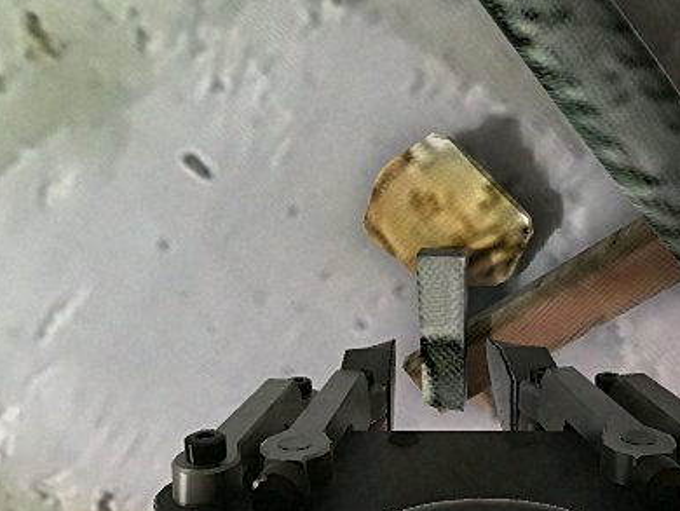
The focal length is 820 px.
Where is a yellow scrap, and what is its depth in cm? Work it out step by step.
Pixel: (436, 183)
Endpoints: (387, 163), (503, 280)
Size in the image = √((503 - 387)² + (280 - 163)²) = 165 px
Real size ≈ 5.5 cm
Depth = focal length · real size / size in the image = 820 · 5.5 / 165 = 27.3 cm
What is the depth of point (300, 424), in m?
0.13
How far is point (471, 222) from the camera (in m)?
0.26
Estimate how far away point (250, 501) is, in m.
0.12
